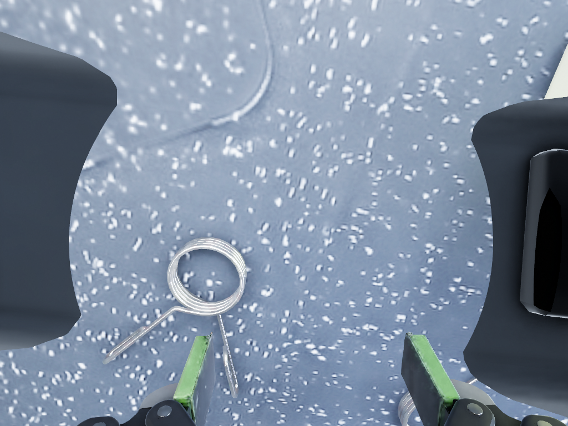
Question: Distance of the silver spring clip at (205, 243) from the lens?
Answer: Along the camera's viewing axis, the silver spring clip at (205, 243) is 258 mm out.

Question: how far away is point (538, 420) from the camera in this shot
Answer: The range from the camera to point (538, 420) is 109 mm.

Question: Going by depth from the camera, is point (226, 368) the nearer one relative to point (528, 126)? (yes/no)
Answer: no

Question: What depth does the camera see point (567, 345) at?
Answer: From the look of it, point (567, 345) is 15 mm from the camera.

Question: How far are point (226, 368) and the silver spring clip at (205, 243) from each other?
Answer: As the crow flies, point (226, 368) to the silver spring clip at (205, 243) is 109 mm.

